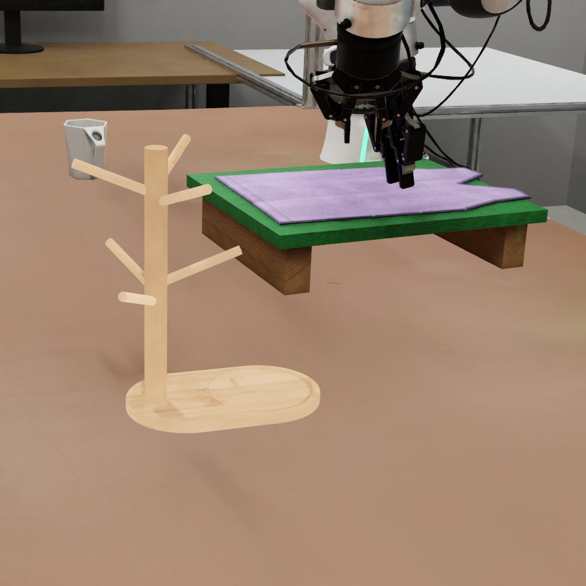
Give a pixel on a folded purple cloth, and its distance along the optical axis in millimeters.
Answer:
[359,187], 1842 millimeters

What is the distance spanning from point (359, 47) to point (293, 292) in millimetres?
433

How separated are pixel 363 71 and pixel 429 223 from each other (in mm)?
388

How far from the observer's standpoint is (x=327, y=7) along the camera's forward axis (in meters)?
1.407

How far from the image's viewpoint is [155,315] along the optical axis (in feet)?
4.029

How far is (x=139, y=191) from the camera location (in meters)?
1.187

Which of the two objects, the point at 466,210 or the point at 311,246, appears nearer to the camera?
the point at 311,246

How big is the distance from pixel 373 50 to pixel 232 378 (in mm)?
409

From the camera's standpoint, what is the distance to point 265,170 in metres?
1.941

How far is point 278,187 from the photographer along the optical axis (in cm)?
181.9

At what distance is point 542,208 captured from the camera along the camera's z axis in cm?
178.7

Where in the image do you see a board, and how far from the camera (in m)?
[240,226], 1.765 m

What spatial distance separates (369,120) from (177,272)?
58.8cm

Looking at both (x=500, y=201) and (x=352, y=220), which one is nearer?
(x=352, y=220)

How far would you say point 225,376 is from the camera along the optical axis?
1343mm

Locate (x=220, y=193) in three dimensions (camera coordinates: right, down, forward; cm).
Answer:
(-11.2, -15.2, 178.8)

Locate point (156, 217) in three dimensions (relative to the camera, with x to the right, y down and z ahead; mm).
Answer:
(-140, -77, 1193)

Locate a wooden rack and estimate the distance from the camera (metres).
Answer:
(214, 404), 1.266 metres

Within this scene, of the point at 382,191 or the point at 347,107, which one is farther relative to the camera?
the point at 382,191

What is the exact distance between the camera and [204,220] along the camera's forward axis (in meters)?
1.900
